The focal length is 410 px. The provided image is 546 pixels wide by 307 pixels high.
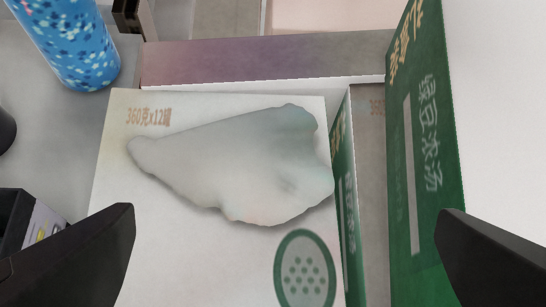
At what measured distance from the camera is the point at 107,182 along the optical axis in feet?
1.078

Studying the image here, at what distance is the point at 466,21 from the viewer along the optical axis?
247 millimetres

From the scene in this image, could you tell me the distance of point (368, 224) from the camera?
12.98 inches

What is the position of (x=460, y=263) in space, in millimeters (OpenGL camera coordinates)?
(46, -27, -100)

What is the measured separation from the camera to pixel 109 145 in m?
0.342

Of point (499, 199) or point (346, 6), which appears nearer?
point (499, 199)

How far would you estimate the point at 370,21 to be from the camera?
17.36 inches

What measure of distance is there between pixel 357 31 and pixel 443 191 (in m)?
0.223

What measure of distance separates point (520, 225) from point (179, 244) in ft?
0.742

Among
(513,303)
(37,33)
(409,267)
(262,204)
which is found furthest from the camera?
(37,33)

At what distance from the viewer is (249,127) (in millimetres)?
340

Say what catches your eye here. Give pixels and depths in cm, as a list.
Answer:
- pale crumpled cloth (272, 144): 32.2 cm
- blue speckled cylinder (83, 59): 37.6 cm

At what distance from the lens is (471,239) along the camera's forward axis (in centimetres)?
9.6

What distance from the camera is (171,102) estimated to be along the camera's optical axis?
36.6 centimetres

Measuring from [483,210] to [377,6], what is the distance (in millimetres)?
314

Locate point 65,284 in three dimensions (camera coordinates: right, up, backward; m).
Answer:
(-0.038, -0.024, -0.074)

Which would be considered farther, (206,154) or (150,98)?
(150,98)

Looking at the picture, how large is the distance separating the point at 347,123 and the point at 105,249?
1.053 feet
